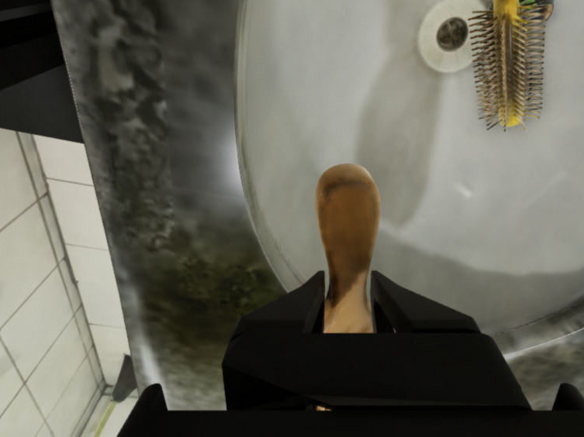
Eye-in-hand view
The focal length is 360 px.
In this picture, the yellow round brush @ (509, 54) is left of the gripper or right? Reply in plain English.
Right for the yellow round brush @ (509, 54).
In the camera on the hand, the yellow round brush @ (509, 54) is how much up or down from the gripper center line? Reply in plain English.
The yellow round brush @ (509, 54) is 10.4cm up.
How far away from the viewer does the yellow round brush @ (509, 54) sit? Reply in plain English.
I'd estimate 23.5cm.
